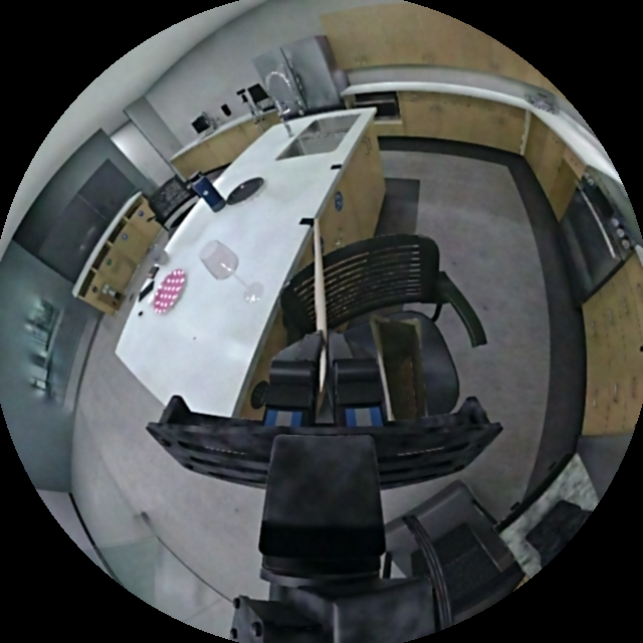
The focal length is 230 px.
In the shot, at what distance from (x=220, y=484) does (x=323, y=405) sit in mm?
1076

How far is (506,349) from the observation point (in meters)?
1.138

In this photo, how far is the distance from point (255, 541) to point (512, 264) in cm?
287.2

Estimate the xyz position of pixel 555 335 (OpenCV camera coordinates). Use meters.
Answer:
(1.668, 0.097, 1.018)

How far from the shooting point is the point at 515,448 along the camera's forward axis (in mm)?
878

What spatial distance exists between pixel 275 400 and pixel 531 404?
1675 millimetres

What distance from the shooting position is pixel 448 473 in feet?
0.282

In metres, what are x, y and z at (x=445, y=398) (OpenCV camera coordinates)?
(0.436, 0.270, 0.691)

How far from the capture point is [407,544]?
2.354ft

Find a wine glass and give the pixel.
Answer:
(219, 268)

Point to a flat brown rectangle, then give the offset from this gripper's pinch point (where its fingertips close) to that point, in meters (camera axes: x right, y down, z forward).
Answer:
(320, 271), offset (-0.003, -0.049, 0.008)

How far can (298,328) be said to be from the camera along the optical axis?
2.291 feet

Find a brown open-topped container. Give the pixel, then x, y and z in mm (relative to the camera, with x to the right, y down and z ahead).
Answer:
(402, 339), at (190, 41, 512)

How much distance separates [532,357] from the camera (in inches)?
41.13

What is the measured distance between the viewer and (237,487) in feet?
4.237

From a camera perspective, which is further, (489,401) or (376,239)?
(489,401)

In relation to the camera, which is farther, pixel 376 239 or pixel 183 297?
pixel 183 297

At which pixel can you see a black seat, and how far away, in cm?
[429,280], 63.4 cm

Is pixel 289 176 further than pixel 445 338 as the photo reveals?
No

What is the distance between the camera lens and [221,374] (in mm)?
611

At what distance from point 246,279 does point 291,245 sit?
18.9 centimetres
